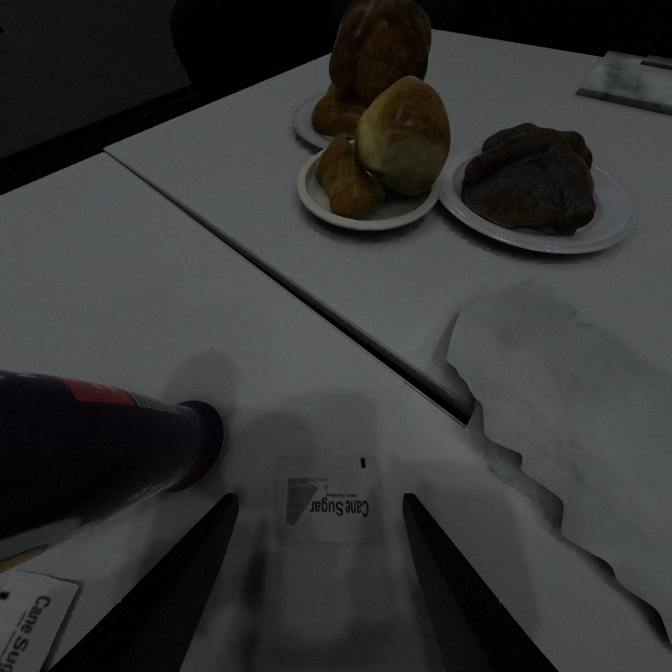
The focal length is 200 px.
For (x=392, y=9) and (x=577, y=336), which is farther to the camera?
(x=392, y=9)

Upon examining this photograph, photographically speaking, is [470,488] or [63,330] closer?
[470,488]

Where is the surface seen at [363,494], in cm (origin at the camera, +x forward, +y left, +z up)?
(10.8, -1.5, -8.7)

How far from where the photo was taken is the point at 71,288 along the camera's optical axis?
0.569 feet

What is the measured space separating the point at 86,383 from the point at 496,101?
55.6cm

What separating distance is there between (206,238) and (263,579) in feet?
0.841

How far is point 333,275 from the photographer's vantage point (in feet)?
0.572

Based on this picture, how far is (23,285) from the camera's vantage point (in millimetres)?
176

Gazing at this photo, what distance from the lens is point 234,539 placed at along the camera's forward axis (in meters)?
0.104

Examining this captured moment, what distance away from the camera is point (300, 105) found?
28.5 cm

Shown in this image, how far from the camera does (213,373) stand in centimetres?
14.1

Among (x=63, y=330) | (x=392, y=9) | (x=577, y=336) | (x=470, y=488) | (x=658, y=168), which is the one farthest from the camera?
(x=658, y=168)

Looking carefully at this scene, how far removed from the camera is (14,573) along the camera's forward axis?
0.328 feet

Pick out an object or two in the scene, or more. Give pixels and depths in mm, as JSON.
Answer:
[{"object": "white sachet", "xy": [334, 513], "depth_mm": 105}, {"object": "dark brown bread", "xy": [549, 195], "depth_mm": 169}, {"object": "golden bread", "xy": [397, 118], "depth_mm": 141}, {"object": "white napkin", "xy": [567, 395], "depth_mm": 124}]

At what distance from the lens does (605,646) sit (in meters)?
0.088

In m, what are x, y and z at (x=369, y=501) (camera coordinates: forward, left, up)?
(0.107, -0.018, -0.090)

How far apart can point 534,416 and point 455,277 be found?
0.113m

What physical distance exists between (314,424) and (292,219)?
0.197 m
